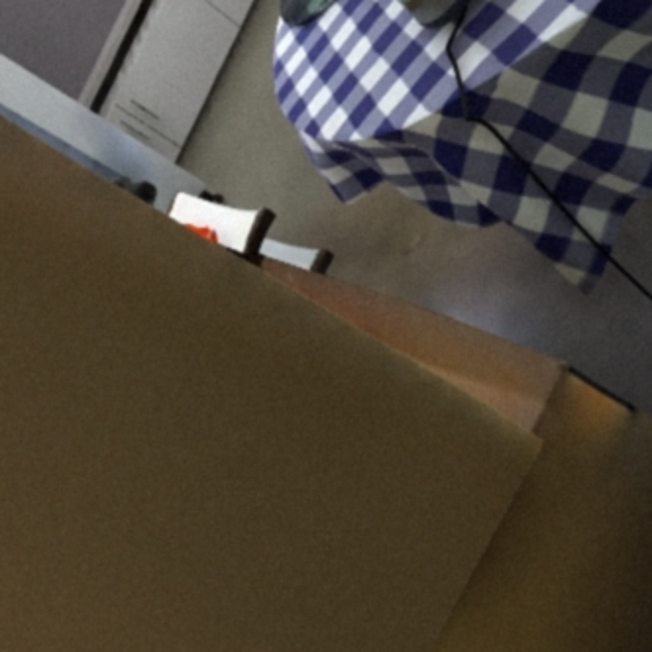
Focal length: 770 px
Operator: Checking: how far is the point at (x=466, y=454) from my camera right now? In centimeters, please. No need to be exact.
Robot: about 60 centimetres
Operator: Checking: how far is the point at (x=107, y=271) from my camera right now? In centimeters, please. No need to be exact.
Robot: about 42 centimetres
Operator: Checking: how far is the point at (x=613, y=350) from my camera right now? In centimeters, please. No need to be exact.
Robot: about 152 centimetres
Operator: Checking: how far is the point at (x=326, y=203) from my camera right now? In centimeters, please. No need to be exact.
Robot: about 252 centimetres
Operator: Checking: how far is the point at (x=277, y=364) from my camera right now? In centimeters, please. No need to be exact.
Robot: about 49 centimetres
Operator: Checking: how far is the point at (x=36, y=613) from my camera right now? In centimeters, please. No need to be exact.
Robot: about 46 centimetres
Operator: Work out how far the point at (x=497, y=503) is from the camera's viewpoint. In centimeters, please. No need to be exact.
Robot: about 63 centimetres
